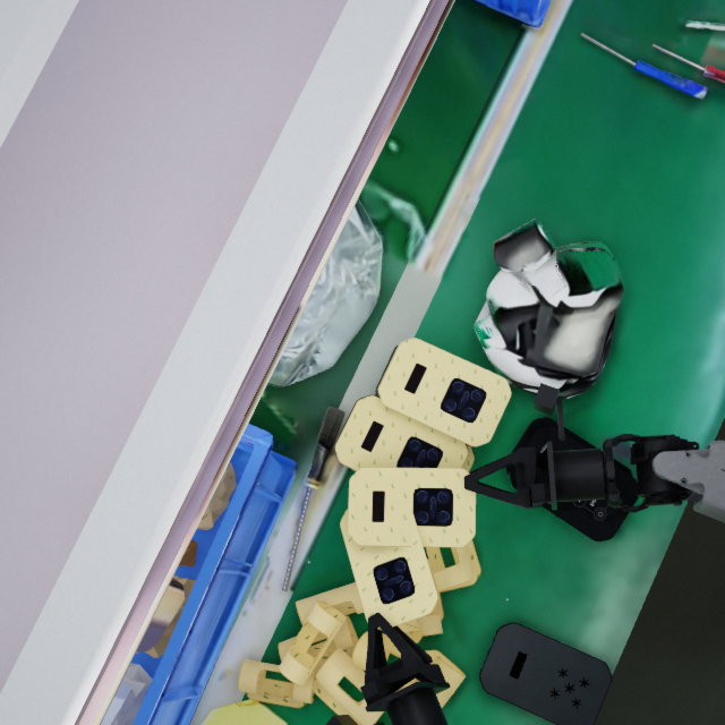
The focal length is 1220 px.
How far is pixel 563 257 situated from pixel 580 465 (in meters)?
0.30

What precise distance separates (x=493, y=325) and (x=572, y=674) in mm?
432

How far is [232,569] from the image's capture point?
1484 millimetres

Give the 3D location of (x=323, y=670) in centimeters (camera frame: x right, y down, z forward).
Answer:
(-4.7, 36.8, 146.0)

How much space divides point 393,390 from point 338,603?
0.883ft

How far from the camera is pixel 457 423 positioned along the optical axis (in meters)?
1.44

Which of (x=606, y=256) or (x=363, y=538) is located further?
(x=606, y=256)

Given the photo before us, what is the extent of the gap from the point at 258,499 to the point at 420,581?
0.24 meters

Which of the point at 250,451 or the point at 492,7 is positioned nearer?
the point at 250,451

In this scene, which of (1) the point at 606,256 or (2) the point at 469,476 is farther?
(1) the point at 606,256

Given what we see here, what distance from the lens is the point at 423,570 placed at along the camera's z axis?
1.37m

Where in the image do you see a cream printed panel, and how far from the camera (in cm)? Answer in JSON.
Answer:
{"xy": [376, 522], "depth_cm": 139.2}

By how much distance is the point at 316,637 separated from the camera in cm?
151.1

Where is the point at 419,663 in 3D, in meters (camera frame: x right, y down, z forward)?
(0.062, 0.328, 1.328)

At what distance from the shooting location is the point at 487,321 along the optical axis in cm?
152.1

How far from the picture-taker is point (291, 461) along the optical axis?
154.4cm

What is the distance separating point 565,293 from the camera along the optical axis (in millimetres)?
1477

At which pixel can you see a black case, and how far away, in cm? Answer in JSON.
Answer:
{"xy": [553, 681], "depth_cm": 146.4}

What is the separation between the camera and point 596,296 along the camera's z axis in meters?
1.48
